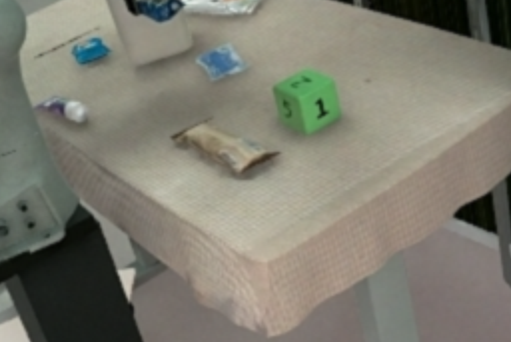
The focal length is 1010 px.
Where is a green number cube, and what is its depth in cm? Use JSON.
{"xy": [312, 113], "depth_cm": 156.4}
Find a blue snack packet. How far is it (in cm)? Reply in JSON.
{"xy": [160, 7], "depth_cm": 170.0}
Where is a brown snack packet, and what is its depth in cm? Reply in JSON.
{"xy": [208, 139], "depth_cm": 157.8}
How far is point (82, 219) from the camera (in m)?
1.472
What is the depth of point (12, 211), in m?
1.430
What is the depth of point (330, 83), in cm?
156.7
